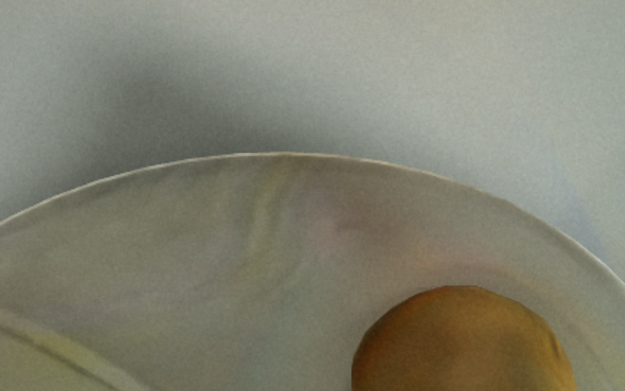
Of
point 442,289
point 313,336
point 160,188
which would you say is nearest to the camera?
point 160,188

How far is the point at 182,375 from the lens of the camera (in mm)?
296

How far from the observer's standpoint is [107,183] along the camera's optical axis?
0.800 feet

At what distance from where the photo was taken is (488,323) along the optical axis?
257mm

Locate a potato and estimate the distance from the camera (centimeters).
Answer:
(447, 381), 25.1 centimeters

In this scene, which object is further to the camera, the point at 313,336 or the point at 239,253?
the point at 313,336

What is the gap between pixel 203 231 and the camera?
0.260 meters

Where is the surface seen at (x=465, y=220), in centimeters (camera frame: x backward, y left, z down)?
(-25.6, -3.7, 0.6)

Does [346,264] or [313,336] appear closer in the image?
[346,264]

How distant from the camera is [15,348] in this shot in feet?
0.909

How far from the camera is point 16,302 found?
0.867ft

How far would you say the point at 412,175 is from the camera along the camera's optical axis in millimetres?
248

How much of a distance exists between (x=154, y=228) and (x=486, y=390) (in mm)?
89

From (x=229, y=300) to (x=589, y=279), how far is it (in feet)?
0.309

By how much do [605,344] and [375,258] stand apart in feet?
0.214

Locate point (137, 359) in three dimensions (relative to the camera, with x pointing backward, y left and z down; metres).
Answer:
(-0.292, 0.049, 0.046)

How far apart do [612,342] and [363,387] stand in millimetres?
68

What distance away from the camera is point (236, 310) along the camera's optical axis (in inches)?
11.26
